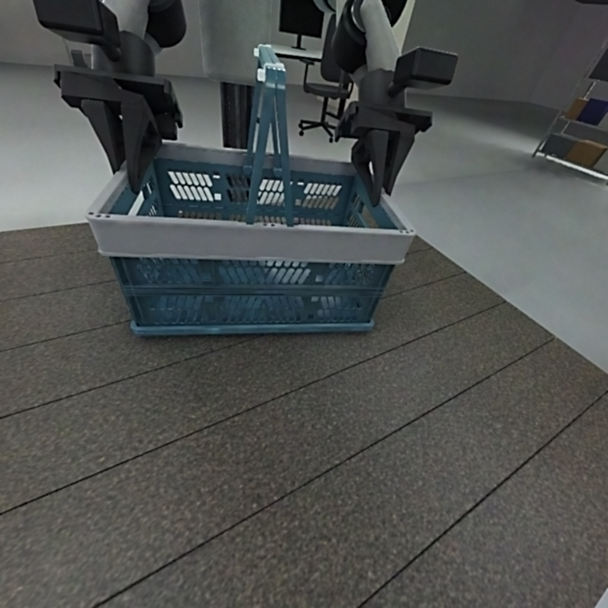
Between the blue crate at column 294, row 286 and the spot at pixel column 300, row 157, the one that lies farther from the camera is the spot at pixel column 300, row 157.
The real-world distance between the spot at pixel column 24, row 588 and the blue crate at column 294, row 286 is approximately 30.0 centimeters.
Measured point to point, the spot at pixel column 80, row 349 and the spot at pixel column 300, row 157 are 36.0 centimeters apart.
The distance between the camera and the spot at pixel column 347, row 345 comes out to 38.0 centimeters.
The depth of the spot at pixel column 311, row 248 is 28.6 centimeters.
Comparing the spot at pixel column 80, row 349 with the spot at pixel column 529, row 505, the object at greater depth is the spot at pixel column 80, row 349.
Relative to the camera, the spot at pixel column 103, row 218 sits at a depth of 23.5 centimeters.
From the lens, the spot at pixel column 24, row 588 is about 19.3 centimeters away.
